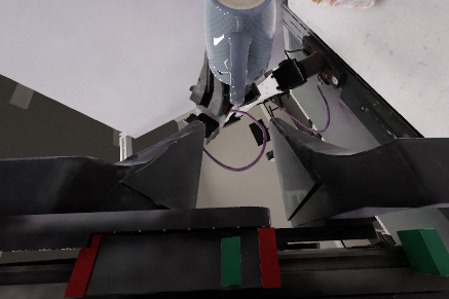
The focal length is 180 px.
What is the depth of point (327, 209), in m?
0.069
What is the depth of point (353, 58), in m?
0.452
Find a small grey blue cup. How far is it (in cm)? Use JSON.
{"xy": [226, 5], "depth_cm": 12.1}
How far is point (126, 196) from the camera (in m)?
0.058
